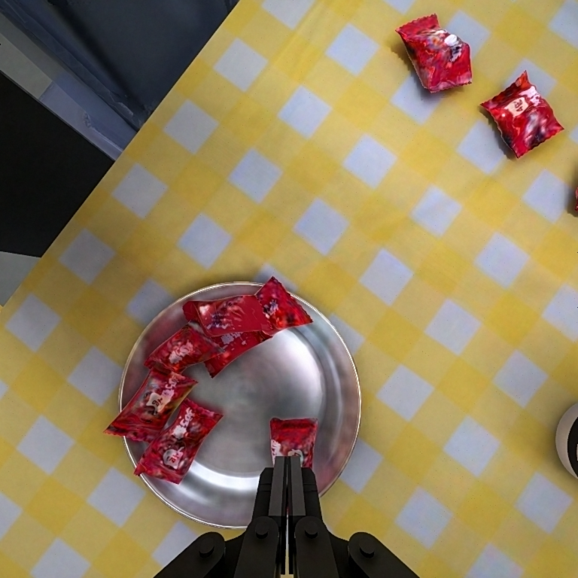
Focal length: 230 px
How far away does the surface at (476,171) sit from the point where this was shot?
15.4 centimetres
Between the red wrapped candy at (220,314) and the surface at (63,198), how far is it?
26.0 centimetres
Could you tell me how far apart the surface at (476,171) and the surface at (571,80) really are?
9.2 centimetres
